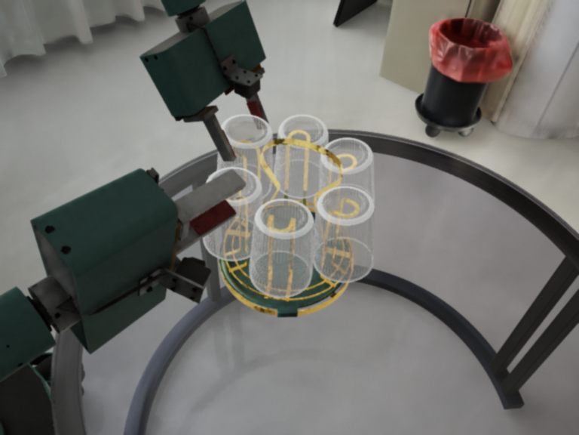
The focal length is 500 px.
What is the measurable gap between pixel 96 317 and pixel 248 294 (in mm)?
352

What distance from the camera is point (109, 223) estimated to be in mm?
294

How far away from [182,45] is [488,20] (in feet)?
5.01

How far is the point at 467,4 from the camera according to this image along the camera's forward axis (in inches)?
61.14

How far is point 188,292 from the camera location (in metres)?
0.37

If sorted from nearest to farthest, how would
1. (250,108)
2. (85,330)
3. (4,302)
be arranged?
(4,302) < (85,330) < (250,108)

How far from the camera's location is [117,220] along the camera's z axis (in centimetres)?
29.7

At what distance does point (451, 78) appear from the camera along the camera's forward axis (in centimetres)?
147.9

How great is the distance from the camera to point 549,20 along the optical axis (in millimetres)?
1426

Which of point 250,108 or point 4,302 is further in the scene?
point 250,108

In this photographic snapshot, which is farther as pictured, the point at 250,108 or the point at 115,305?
the point at 250,108

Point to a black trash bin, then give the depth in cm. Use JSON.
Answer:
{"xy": [461, 42], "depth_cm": 159.0}

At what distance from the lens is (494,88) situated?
1640 millimetres

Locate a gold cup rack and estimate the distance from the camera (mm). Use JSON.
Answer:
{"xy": [274, 142], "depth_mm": 579}

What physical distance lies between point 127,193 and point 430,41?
4.604 feet

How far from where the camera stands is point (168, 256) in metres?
0.36

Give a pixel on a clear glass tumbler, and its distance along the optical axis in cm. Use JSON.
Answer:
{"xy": [287, 234], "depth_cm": 53.9}

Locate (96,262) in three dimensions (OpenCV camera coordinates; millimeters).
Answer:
(-110, 26, 285)

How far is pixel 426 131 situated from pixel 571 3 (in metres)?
0.53

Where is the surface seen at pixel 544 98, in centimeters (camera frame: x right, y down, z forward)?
(81.1, -37.7, 158.0)
